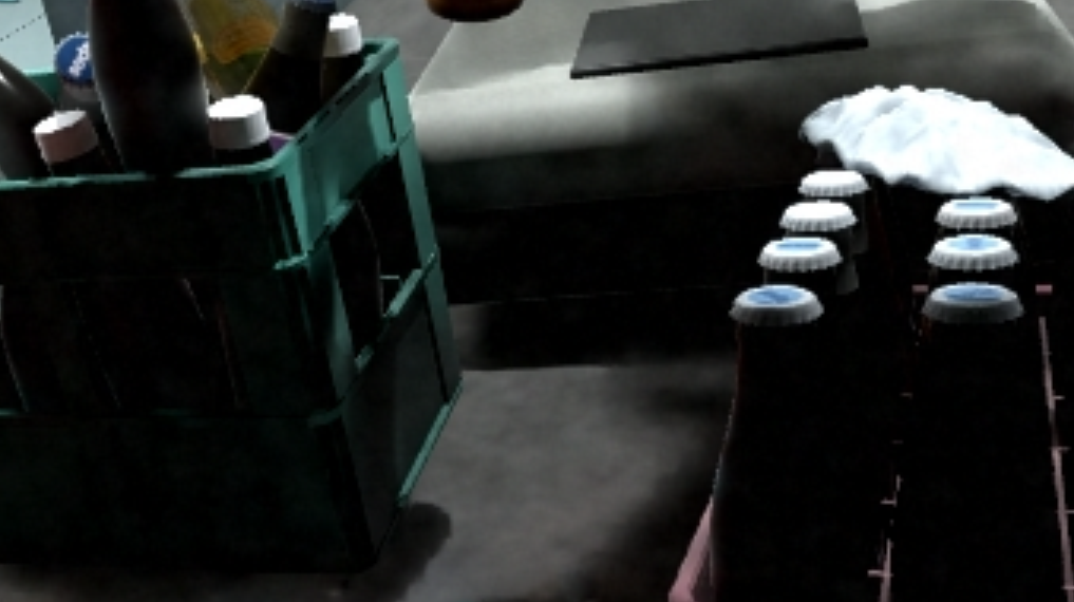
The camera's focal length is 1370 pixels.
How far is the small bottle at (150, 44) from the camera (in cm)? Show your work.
Real span ≈ 5.2 cm
Edges: (89, 58), (193, 36)
Apparent span = √((193 - 89)² + (58 - 36)²) = 106 px
Distance = focal length · real span / apparent span = 1370 · 5.2 / 106 = 67.2 cm
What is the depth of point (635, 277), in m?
0.95
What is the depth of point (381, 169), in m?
0.84
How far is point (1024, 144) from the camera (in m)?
0.60
